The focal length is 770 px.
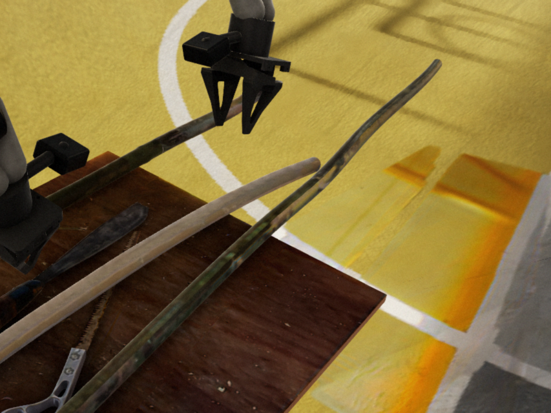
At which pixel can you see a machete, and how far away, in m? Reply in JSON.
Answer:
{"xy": [122, 222], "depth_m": 1.054}

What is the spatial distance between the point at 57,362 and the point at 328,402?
101.5 cm

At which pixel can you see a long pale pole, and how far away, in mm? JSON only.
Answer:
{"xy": [274, 180], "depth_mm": 1181}

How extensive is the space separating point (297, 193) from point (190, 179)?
1.32m

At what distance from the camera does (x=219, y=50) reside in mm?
897

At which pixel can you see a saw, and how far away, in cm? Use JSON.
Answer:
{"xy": [78, 355], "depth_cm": 84.0}

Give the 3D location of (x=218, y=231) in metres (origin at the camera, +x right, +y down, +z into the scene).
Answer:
(-0.080, 0.035, 1.078)

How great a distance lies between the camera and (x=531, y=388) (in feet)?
6.17

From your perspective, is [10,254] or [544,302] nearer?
[10,254]

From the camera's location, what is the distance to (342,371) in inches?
72.37

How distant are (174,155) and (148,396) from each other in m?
1.75

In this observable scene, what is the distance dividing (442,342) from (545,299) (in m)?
0.40

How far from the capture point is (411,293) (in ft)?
6.93

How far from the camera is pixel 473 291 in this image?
7.084 ft

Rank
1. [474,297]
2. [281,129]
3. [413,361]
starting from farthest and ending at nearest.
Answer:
[281,129] > [474,297] > [413,361]

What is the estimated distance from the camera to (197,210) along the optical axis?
3.491 ft

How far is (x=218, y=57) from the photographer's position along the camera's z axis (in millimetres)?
899

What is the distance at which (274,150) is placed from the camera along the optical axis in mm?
2639

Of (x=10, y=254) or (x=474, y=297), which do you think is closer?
(x=10, y=254)

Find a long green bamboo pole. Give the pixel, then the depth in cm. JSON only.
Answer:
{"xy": [146, 344], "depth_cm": 84.9}

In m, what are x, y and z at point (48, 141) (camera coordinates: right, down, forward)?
(-0.237, -0.069, 0.803)
